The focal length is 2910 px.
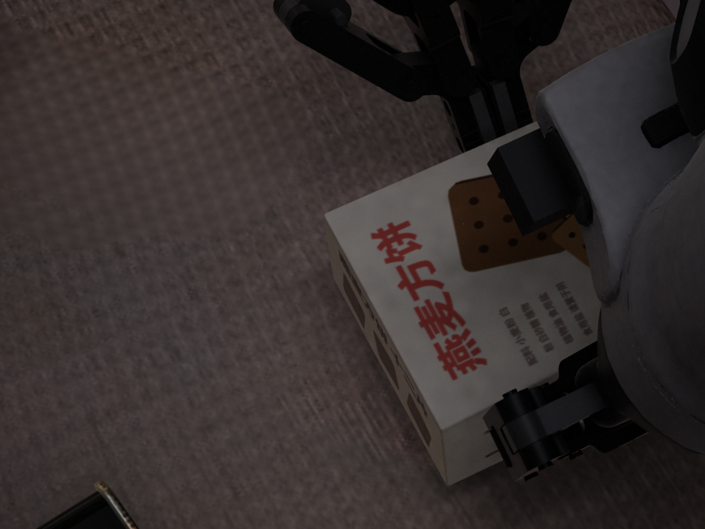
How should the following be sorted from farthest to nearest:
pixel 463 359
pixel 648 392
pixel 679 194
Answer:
pixel 463 359 → pixel 648 392 → pixel 679 194

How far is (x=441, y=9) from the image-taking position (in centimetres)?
104.1

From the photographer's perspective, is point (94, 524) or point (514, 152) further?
point (94, 524)

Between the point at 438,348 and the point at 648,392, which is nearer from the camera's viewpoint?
the point at 648,392

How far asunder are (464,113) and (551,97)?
221 millimetres

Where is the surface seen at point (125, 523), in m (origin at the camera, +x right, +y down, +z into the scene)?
(-0.081, 0.093, 1.043)

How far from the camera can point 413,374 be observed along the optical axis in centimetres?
101.7

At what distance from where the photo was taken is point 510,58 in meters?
1.062

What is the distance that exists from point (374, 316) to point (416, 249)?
0.094 ft

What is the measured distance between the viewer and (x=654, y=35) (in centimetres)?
85.9

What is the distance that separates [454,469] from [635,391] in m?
0.198

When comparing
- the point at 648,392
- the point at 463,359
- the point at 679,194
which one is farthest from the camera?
the point at 463,359

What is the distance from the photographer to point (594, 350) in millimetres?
952

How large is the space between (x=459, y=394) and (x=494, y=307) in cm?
3.6

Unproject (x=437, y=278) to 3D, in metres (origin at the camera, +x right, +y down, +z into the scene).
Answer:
(0.030, 0.005, 1.035)

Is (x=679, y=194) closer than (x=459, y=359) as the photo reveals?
Yes

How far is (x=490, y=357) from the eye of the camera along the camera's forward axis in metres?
1.018

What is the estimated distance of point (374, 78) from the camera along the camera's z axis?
3.444 feet

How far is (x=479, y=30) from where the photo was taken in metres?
1.056

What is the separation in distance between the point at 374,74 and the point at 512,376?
123 millimetres

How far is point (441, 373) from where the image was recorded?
3.334 feet

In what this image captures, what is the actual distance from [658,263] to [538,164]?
0.107 metres

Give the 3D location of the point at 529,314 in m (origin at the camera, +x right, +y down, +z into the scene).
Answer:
(0.063, 0.018, 1.025)
